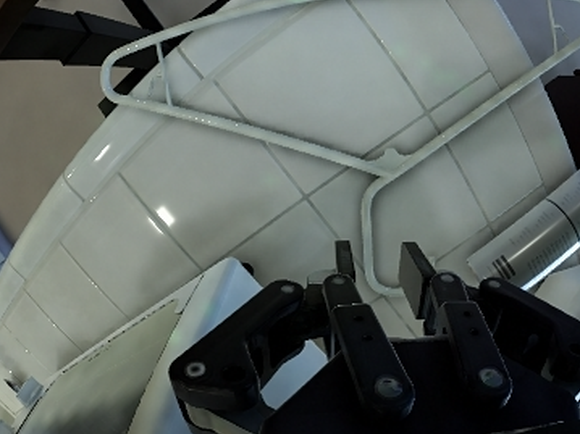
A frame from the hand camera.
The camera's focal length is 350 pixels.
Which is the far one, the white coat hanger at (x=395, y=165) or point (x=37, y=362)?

Point (x=37, y=362).

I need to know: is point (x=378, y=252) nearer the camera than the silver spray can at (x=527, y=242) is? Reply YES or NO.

NO.

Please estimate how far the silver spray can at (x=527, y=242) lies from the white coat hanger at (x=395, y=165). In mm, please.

About 120 millimeters.

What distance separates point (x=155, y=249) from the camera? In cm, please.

About 28.8 centimeters.

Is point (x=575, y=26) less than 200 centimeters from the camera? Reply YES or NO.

YES.

